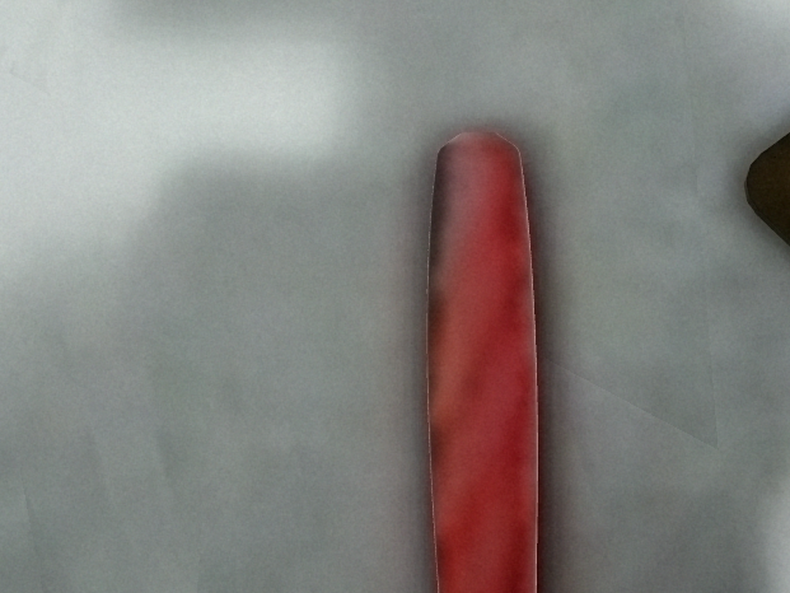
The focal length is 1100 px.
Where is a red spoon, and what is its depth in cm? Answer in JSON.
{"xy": [489, 232], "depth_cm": 16.7}
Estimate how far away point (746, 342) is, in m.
0.17
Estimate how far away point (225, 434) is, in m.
0.17
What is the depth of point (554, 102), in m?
0.18
